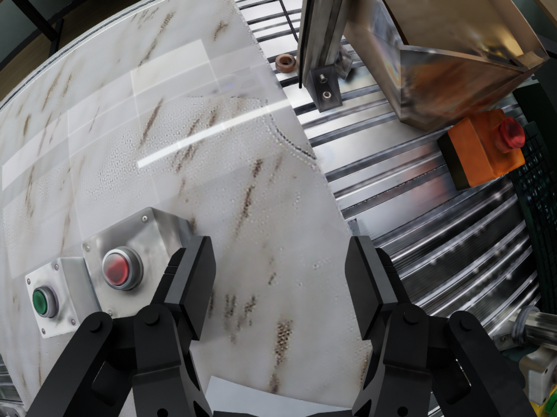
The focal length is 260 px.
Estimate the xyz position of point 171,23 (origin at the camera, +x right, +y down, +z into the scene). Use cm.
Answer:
(-15.7, -27.2, 29.1)

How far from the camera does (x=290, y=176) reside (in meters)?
0.254

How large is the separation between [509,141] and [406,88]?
124mm

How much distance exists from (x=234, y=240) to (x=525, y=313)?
14.24 inches

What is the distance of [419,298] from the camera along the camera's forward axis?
247mm

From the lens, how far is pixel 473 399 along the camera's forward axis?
42 mm

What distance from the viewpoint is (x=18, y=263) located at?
0.237 meters

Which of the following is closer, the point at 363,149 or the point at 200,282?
the point at 200,282

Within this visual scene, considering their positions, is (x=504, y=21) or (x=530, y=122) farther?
(x=530, y=122)

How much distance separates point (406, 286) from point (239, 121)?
0.247 metres

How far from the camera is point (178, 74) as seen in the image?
275 millimetres

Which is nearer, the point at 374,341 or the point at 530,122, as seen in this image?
the point at 374,341

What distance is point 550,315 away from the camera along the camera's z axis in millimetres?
170

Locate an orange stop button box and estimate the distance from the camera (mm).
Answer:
(478, 159), 202 mm

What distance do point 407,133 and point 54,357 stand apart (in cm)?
54.1

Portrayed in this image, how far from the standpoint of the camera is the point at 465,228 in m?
0.247

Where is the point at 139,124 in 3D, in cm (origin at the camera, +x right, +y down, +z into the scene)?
(-16.3, -9.9, 26.5)

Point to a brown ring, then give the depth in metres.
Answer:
[278,63], 0.262 metres

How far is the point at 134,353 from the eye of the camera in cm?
6.1
